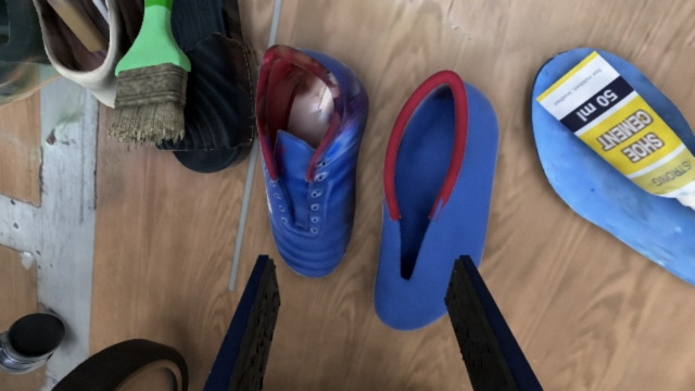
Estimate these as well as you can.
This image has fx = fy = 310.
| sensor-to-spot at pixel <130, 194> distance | 37.9 cm |
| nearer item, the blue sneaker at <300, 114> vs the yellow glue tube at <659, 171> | the yellow glue tube |
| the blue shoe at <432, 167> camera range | 28.1 cm |
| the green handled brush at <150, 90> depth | 23.1 cm |
